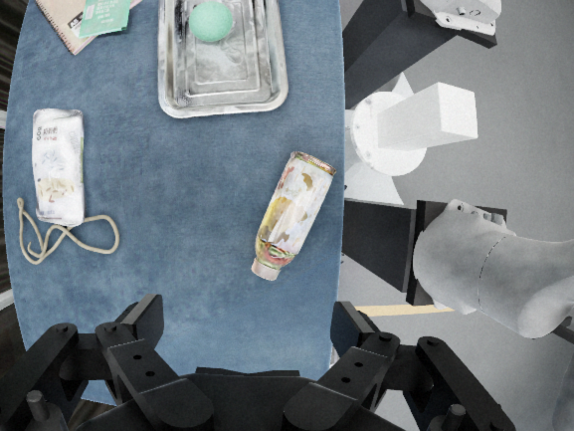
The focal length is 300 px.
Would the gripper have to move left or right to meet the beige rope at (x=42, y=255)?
left
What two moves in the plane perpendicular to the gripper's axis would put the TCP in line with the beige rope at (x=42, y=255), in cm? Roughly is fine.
left by 34cm, down by 4cm
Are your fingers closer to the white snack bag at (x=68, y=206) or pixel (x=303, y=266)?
pixel (x=303, y=266)
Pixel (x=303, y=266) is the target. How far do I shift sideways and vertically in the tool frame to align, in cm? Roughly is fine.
right by 8cm, down by 6cm
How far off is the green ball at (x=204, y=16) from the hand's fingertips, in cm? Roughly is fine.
38cm
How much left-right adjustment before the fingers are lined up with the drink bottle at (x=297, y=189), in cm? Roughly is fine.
right by 6cm
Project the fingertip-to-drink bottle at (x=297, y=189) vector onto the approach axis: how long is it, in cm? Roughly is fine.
23cm
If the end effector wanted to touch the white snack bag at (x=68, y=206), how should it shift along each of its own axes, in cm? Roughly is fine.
left by 27cm, up by 4cm, forward by 26cm
